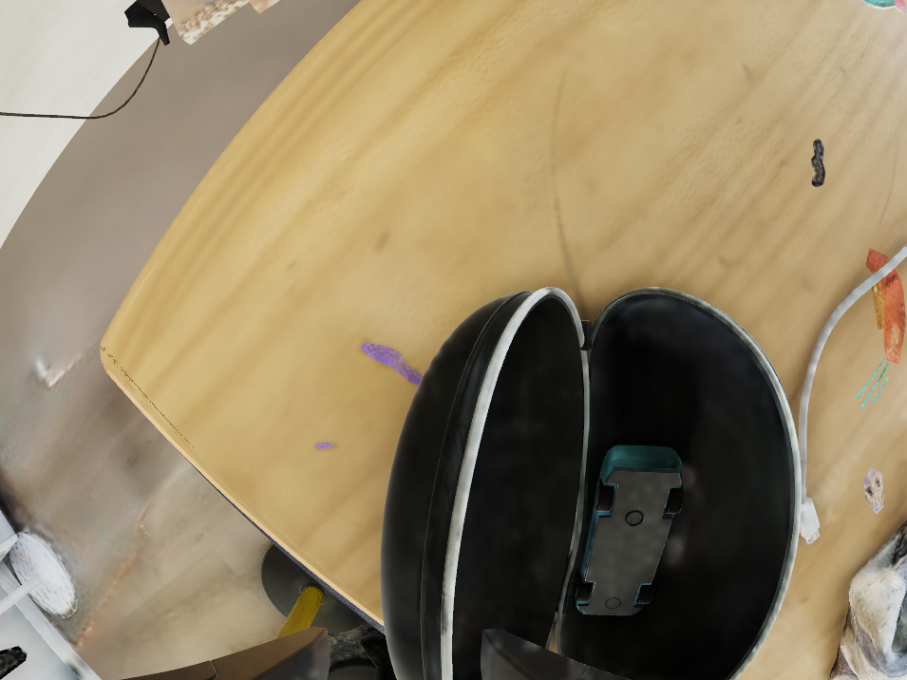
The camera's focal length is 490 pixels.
Which is closer to the gripper's fingertips, the toy car at (625, 487) or the white cable? -> The toy car.
Estimate the left/right move needed to align the gripper with the spot at pixel (265, 420). (Unit: centimetres) No need to be exact. -> Left by 5 cm.
For alignment with the spot at pixel (256, 247), is a rightward move of the end effector required? -> No.
Looking at the image, how far left or right of the fingertips is the spot at pixel (287, 163)? (Unit: centimetres) No need to be exact. -> Left by 4 cm.
Tool tip moves 14 cm along its heading. Still short of the spot at pixel (287, 163) afterwards? -> No.
How far above or below the gripper's pointing line does the spot at pixel (287, 163) sit in the in-hand camera? (Unit: centimetres) No need to be exact. -> Up by 13 cm.
